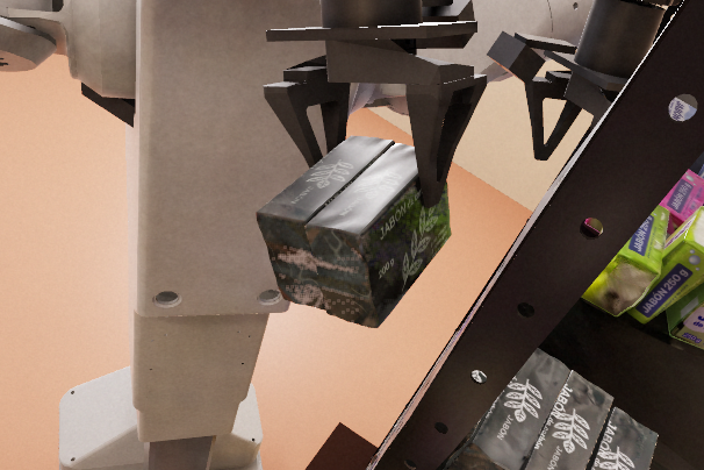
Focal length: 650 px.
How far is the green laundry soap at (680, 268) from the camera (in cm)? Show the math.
True span ≈ 4.1 cm
Endpoints: (663, 251), (698, 286)
Span in pixels = √((698 - 663)² + (286 - 251)²) = 49 px
Distance = focal length · true span / span in pixels = 650 · 4.1 / 49 = 54.4 cm
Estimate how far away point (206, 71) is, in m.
0.527
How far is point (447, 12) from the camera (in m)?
0.422
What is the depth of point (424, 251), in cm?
40.6
